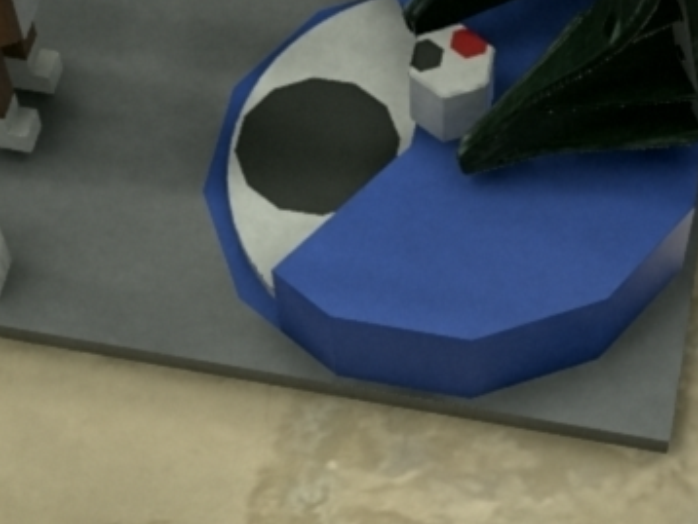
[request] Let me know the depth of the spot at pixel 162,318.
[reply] 661mm
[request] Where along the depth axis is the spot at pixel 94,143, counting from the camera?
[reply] 698mm
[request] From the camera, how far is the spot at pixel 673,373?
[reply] 642mm
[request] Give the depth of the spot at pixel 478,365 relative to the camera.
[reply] 621mm
